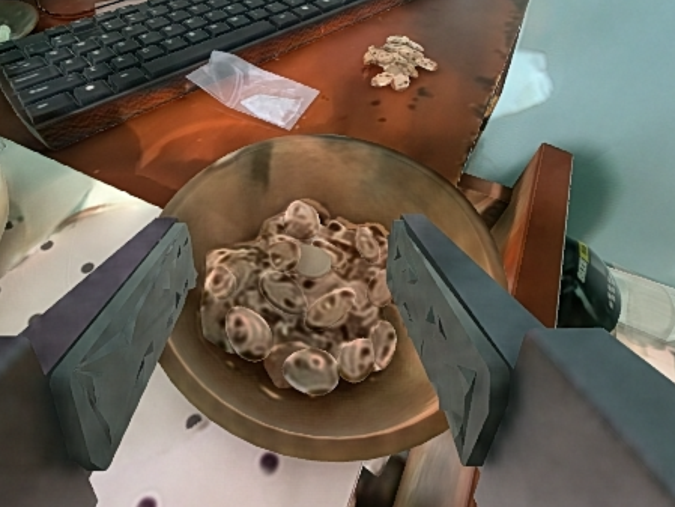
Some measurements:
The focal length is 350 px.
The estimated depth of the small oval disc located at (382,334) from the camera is 4.4 inches.
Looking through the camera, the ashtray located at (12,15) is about 10.6 inches away.
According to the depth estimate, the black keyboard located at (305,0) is 11.3 inches from the camera.
